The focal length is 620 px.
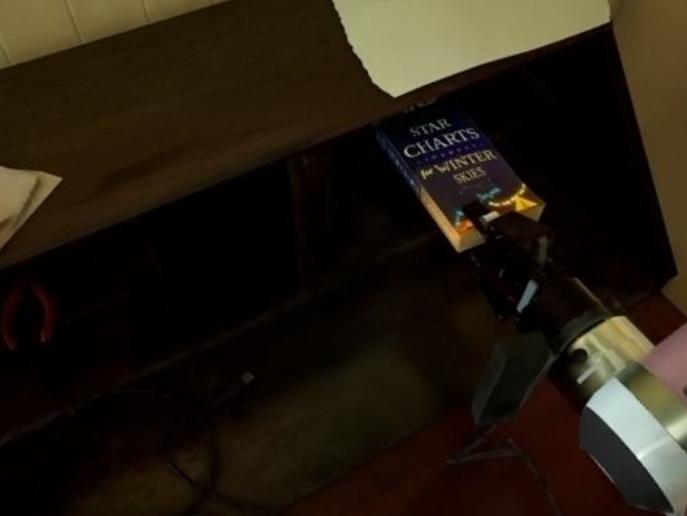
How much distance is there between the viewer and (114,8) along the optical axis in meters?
0.732

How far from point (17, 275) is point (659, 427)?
2.026 feet

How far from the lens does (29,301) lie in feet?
2.110

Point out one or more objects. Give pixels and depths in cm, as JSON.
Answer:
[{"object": "black usb cable", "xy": [233, 387], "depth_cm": 72.4}]

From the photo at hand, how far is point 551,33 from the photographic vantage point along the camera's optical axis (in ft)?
2.388

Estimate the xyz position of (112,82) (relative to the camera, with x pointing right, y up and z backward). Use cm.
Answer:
(-24.8, 18.8, -67.2)

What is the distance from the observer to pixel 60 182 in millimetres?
582

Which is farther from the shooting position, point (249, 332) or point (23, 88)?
point (249, 332)

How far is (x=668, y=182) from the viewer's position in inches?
51.82

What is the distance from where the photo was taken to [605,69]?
76.0 centimetres

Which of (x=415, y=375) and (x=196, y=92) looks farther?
(x=415, y=375)

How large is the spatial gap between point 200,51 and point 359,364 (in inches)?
16.02

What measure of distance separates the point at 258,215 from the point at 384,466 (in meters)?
0.306

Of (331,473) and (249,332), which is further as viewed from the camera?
(249,332)

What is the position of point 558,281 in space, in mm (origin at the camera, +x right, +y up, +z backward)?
(194, -22, -564)

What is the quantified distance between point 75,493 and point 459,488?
41.0 centimetres

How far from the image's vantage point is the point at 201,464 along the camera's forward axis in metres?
0.676

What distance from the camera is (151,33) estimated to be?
0.727 m
